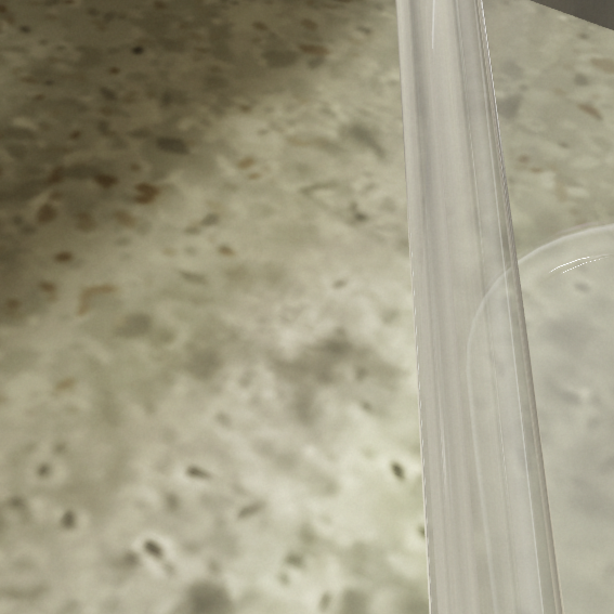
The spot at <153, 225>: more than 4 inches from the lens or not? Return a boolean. true
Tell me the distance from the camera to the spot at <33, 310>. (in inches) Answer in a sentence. The depth is 6.6 inches.
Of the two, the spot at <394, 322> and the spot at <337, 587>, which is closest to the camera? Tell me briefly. Looks like the spot at <337, 587>.
